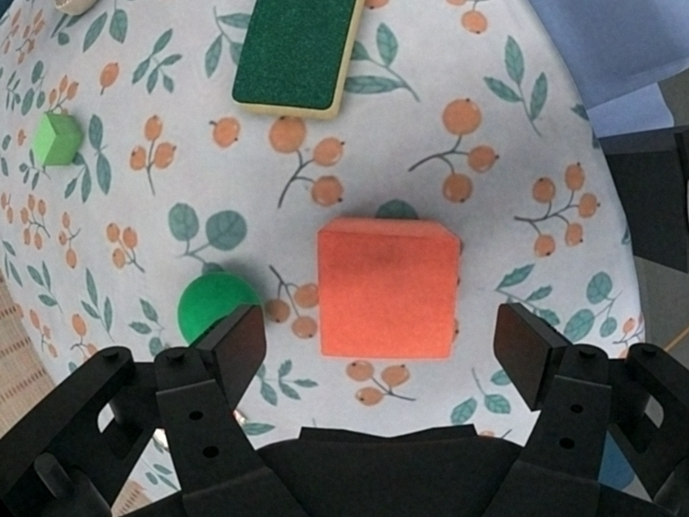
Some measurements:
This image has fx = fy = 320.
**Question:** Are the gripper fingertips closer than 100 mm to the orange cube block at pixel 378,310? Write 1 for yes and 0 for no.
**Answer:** 1

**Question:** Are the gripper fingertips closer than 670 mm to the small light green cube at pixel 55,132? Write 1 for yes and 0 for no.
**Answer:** 1

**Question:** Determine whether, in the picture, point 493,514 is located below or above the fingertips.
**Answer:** below

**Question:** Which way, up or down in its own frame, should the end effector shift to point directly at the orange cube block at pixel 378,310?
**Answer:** down

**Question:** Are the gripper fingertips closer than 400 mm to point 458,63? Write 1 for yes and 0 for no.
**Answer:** 1

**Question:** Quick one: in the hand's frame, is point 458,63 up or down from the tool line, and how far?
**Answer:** up 139 mm

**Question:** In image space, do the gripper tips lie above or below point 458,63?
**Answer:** below

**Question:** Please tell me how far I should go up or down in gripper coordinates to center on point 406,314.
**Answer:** down 15 mm

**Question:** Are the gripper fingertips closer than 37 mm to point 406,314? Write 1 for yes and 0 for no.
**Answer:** 0

